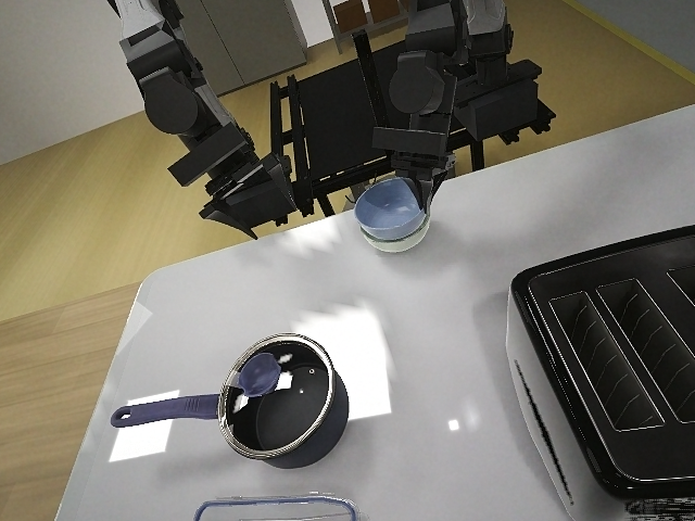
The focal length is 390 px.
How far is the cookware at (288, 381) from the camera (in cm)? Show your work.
Physical size ≈ 16.3 cm
Endpoints: (228, 442), (322, 348)
Size in the image = sqrt((322 - 228)^2 + (442 - 348)^2) = 133 px
Depth = focal length * physical size / size in the image = 390 * 16.3 / 133 = 47.8 cm
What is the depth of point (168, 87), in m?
0.44
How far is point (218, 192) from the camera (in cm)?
58.7
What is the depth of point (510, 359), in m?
0.51
